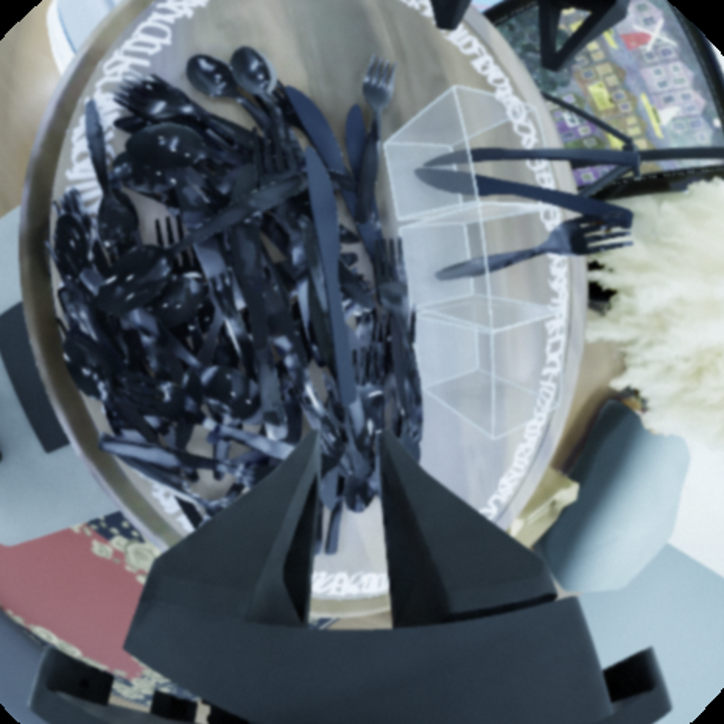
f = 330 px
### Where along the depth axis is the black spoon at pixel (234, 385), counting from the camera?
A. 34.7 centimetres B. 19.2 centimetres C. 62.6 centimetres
B

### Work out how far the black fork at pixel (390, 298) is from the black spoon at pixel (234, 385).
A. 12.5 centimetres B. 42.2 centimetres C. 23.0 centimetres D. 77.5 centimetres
A

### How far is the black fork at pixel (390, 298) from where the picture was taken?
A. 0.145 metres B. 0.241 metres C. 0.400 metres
B

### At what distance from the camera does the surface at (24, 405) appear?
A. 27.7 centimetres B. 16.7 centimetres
A

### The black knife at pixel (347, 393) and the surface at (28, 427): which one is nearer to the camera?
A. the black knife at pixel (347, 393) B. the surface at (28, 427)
A

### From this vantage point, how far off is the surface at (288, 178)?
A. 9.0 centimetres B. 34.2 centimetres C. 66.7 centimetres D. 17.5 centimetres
D

